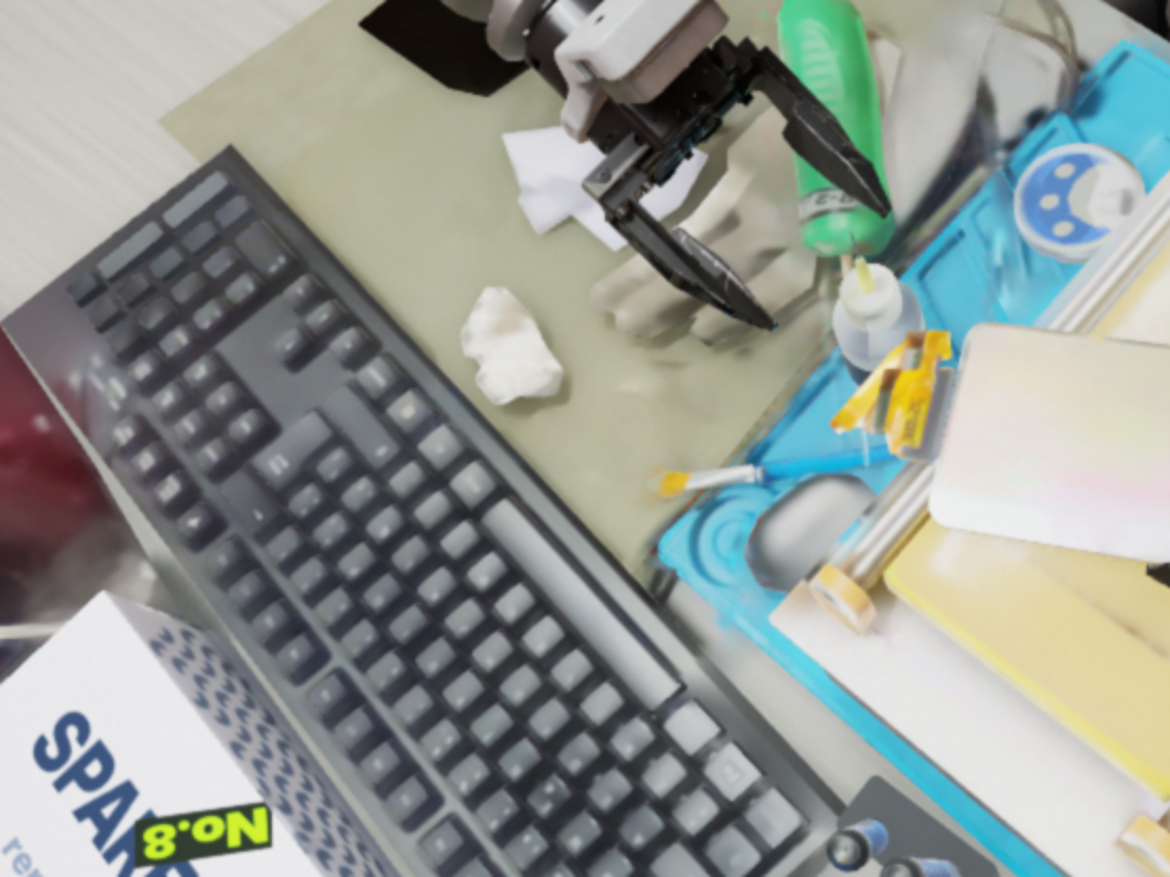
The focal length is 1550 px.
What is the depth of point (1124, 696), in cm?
47.0
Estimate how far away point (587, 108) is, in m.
0.574
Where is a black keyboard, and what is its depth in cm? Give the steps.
Pixel: (595, 854)
Endpoints: (285, 703), (556, 492)
Apparent size = sqrt((556 - 285)**2 + (703 - 492)**2) = 343 px
True size ~ 14.1 cm
Distance from the camera = focal length * true size / apparent size = 1550 * 14.1 / 343 = 63.7 cm
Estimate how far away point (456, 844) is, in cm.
59.9
